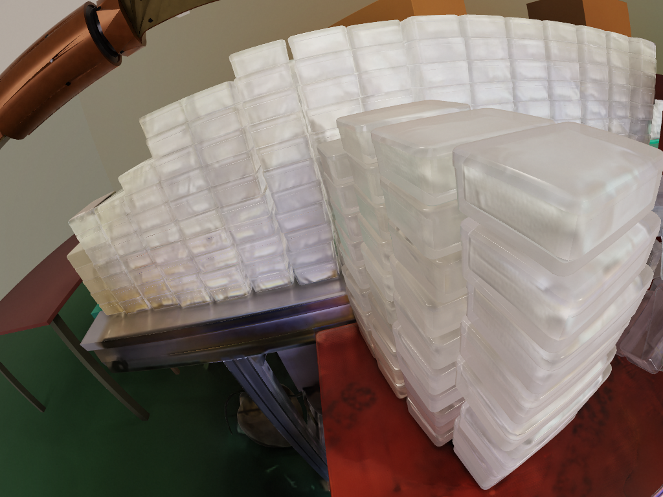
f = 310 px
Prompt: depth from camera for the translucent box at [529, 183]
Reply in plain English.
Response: The translucent box at [529, 183] appears at a camera distance of 7.0 cm.

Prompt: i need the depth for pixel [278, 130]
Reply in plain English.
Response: From the look of it, pixel [278, 130] is 29.6 cm from the camera.

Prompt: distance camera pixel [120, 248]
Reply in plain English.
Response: The camera is separated from pixel [120, 248] by 35.9 cm.

